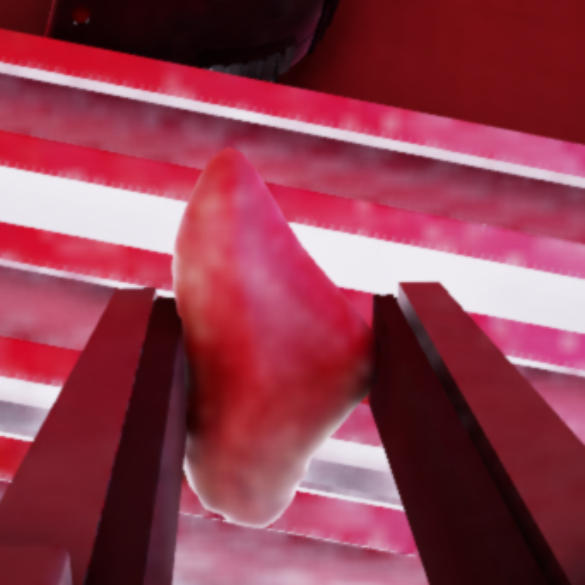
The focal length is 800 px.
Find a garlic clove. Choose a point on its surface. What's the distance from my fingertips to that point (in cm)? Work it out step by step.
Where the fingertips would meet: at (277, 348), depth ≈ 8.3 cm
Garlic clove: at (262, 325), depth ≈ 7.1 cm
Forward = object depth − fingertip depth = 7.1 − 8.3 = -1.2 cm
Right of the fingertips ≈ -0.2 cm
Down from the fingertips ≈ -0.3 cm
Distance = √(forward² + right² + down²) = √((-1.2)² + (-0.2)² + (-0.3)²) = 1.3 cm
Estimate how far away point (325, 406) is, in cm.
7.4
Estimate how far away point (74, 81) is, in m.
0.14
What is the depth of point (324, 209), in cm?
13.4
